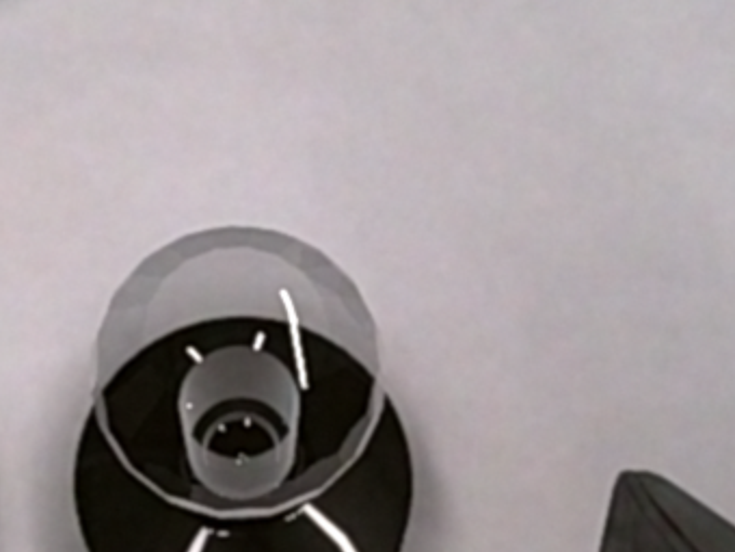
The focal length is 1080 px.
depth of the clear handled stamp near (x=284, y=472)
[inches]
4.5 in

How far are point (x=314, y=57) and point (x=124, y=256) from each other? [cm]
6.0 cm

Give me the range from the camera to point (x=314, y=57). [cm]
22.7 cm

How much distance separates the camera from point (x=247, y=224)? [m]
0.208 m

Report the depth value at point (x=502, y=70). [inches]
9.0 in

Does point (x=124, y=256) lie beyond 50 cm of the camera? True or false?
false

